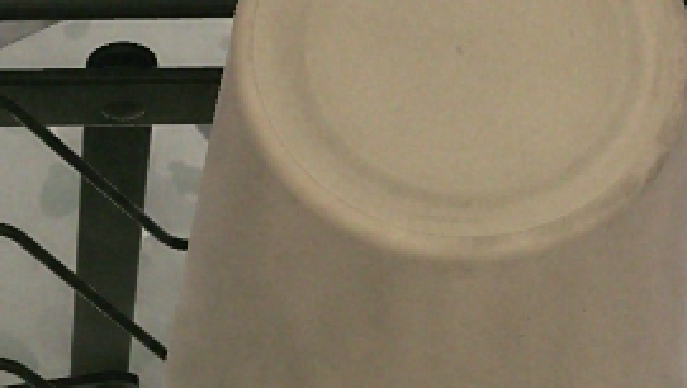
- How much distance lies between the surface at (335,320) and the beige cup at (422,348), point to point?
A: 127mm
B: 27mm
C: 12mm
D: 58mm
- C
- Quick one: the beige cup at (422,348) or the surface at (87,115), which is farther out from the camera?
A: the surface at (87,115)
B: the beige cup at (422,348)
- A
- What's the length of the vector from the surface at (503,313) to the surface at (87,115)?
A: 122mm
B: 193mm
C: 78mm
D: 49mm
- A
- Tell me how far into the scene the surface at (110,285) sits, measured from the camera.
A: 977mm
B: 2603mm
C: 598mm
D: 1595mm
- C
- Please report the distance between the lens and the surface at (335,320).
A: 428mm
B: 907mm
- A
- farther from camera: the surface at (302,234) or the surface at (19,176)?
A: the surface at (302,234)
B: the surface at (19,176)
- B
- camera to the surface at (297,138) distance pls
A: 101mm
B: 412mm
C: 204mm
- B
- How far does the camera sit from the surface at (503,313)?
A: 1377mm
B: 231mm
C: 419mm
D: 759mm
- C
